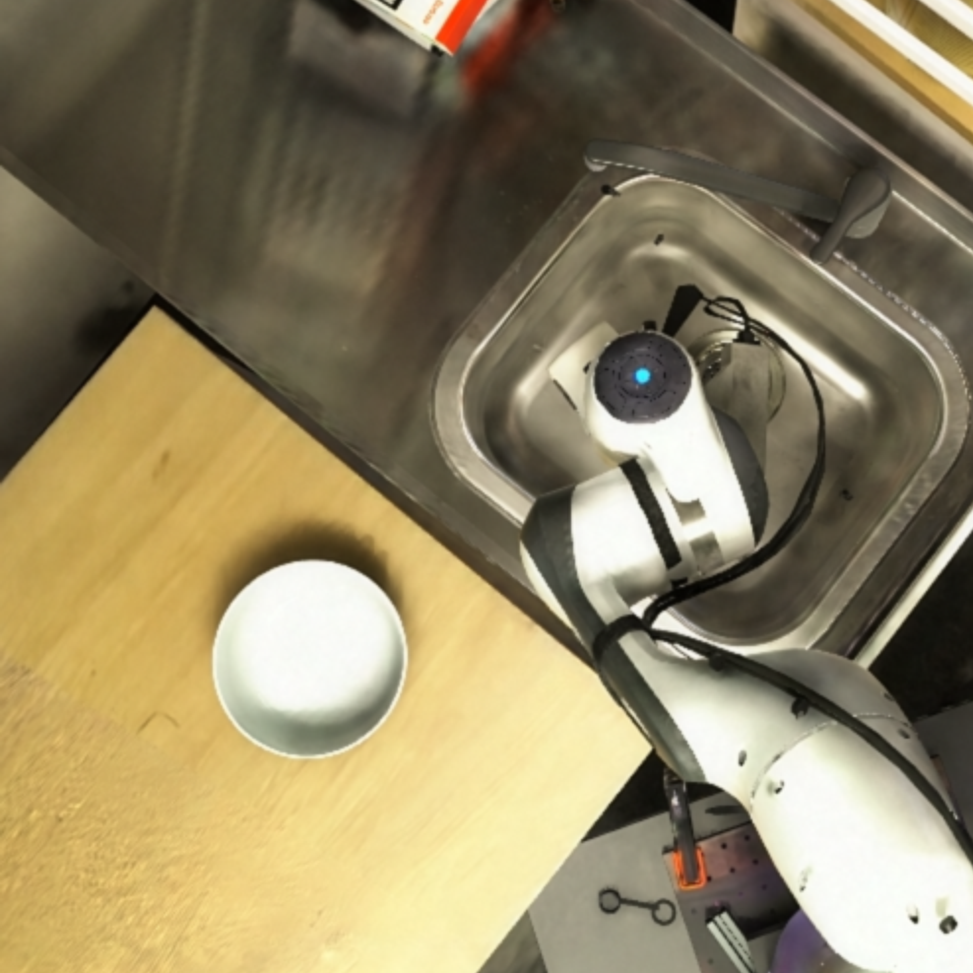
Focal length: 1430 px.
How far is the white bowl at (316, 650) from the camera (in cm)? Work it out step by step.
Actual size ≈ 17.7 cm
Edges: (310, 559), (310, 757)
Size in pixels = 757 - 559 = 198 px
Distance from the camera = focal length * actual size / size in pixels = 1430 * 17.7 / 198 = 127.8 cm
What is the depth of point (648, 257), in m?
1.56
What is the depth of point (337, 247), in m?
1.42
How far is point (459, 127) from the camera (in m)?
1.44
